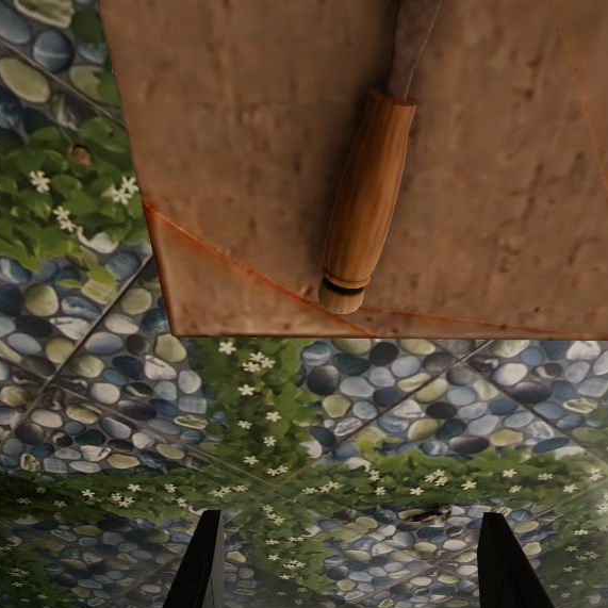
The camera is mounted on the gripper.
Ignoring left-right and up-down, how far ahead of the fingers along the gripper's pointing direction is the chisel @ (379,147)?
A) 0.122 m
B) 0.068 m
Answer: A) 0.122 m
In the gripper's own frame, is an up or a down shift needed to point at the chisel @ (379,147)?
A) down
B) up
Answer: B) up
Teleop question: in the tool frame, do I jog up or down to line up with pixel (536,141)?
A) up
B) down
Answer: A) up
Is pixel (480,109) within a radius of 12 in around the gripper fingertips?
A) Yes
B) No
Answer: A) Yes
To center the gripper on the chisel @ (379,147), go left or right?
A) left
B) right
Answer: B) right
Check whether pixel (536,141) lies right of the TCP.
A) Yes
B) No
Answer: A) Yes
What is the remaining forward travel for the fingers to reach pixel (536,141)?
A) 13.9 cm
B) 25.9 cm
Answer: A) 13.9 cm
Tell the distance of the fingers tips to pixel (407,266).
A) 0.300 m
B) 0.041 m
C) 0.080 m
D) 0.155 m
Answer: D) 0.155 m
